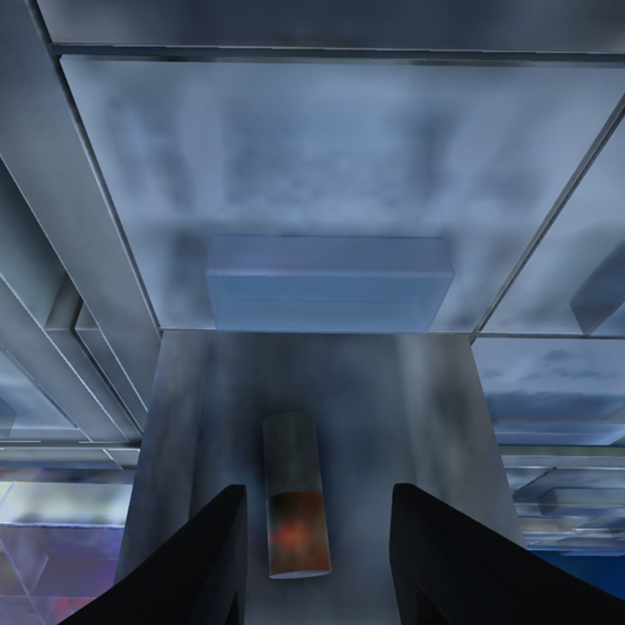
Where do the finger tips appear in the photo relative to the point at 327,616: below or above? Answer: Above
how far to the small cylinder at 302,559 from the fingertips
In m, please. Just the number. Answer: 0.029
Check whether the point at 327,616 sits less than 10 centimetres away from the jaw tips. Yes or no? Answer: Yes
